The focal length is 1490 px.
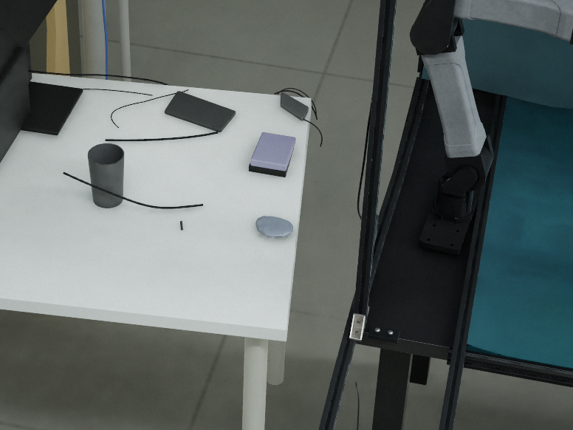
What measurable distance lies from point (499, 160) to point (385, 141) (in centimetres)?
132.6

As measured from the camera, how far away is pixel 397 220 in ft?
8.33

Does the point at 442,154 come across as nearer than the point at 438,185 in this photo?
No

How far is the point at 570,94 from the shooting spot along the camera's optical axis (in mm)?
2803

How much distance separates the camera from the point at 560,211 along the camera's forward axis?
2.57 m

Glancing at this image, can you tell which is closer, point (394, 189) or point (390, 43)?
point (390, 43)

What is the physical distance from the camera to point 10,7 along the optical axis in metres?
2.60

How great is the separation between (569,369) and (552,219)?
1.195 ft

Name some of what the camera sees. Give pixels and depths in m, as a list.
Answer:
- power adapter [300,112]: 2.791 m
- box [280,151]: 2.664 m

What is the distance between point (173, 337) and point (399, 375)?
100.8 cm

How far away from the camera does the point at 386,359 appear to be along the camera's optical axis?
2431 mm

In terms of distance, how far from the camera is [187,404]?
3192 millimetres

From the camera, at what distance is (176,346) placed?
10.931ft

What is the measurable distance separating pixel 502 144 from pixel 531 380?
2.564ft

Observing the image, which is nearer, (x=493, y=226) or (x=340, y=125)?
(x=493, y=226)

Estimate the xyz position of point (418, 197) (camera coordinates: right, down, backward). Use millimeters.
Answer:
(228, -30, -2591)

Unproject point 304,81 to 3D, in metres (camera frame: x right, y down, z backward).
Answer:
(0.051, -0.374, -4.190)

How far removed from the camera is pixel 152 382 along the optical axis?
3.24 m
